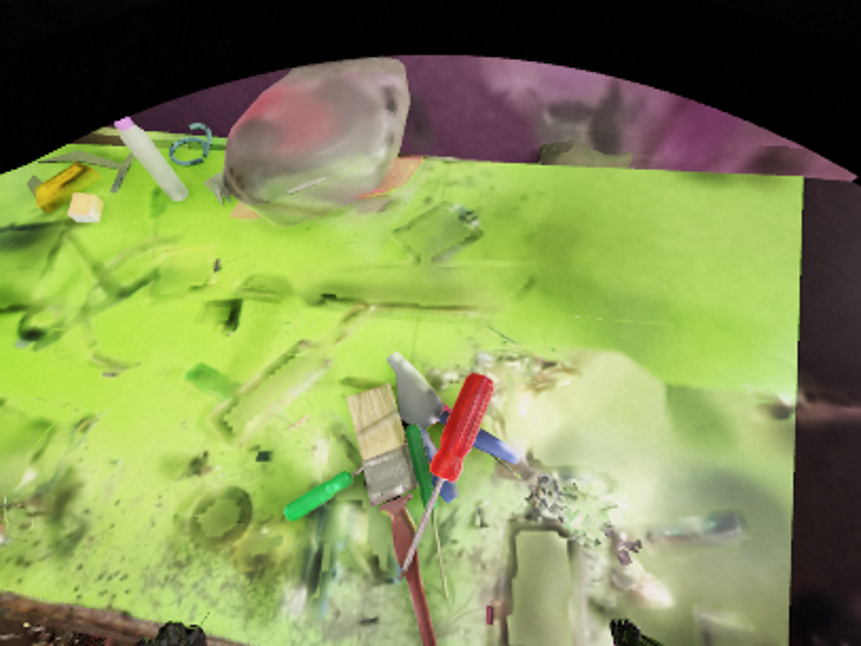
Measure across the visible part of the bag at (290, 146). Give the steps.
Real span ~ 25.3 cm
Opposite edges: (224, 160), (404, 125)
Span in the image = sqrt((404 - 224)**2 + (160 - 125)**2) = 183 px
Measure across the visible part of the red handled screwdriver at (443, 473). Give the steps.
Real span ~ 19.9 cm
Opposite edges: (401, 580), (483, 375)
Span in the image = sqrt((483 - 401)**2 + (580 - 375)**2) = 221 px
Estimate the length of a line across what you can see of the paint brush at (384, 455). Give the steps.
Real span ~ 16.1 cm
Opposite edges: (369, 390), (407, 552)
Span in the image = sqrt((407 - 369)**2 + (552 - 390)**2) = 166 px
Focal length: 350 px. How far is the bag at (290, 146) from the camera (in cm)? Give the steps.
Distance = focal length * real span / span in the image = 350 * 25.3 / 183 = 48.4 cm
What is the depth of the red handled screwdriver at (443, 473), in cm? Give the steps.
Distance = focal length * real span / span in the image = 350 * 19.9 / 221 = 31.5 cm
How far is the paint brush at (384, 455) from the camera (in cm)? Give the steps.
Distance = focal length * real span / span in the image = 350 * 16.1 / 166 = 33.9 cm
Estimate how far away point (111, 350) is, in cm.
44.2
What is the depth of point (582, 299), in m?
0.462
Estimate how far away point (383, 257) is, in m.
0.498
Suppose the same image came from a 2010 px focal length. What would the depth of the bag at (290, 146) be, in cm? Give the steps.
Distance = focal length * real span / span in the image = 2010 * 25.3 / 183 = 277.9 cm
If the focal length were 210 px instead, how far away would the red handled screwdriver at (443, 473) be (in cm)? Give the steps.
Distance = focal length * real span / span in the image = 210 * 19.9 / 221 = 18.9 cm
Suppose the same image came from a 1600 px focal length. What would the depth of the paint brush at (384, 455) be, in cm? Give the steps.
Distance = focal length * real span / span in the image = 1600 * 16.1 / 166 = 155.2 cm
